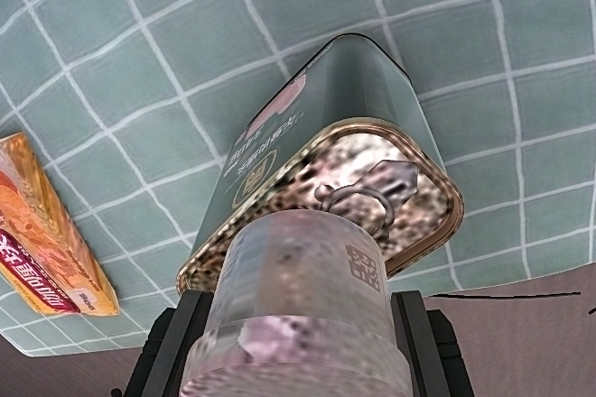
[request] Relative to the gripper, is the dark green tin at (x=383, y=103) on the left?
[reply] no
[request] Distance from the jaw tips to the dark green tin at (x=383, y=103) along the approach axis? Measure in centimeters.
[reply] approximately 3.9 centimeters
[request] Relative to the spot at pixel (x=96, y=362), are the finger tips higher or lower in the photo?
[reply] higher
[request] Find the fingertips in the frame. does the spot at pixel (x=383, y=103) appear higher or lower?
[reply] higher
